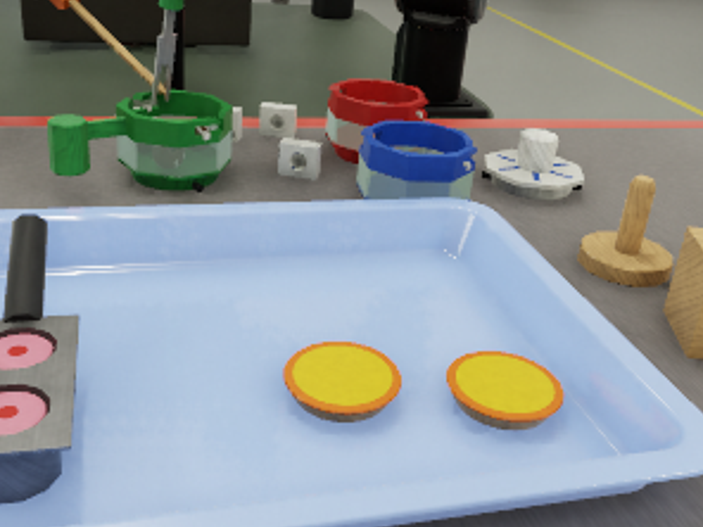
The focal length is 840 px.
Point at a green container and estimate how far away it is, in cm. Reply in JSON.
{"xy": [165, 141], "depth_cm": 57.2}
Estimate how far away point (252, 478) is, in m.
0.335
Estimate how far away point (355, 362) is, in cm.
39.5
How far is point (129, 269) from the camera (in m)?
0.481
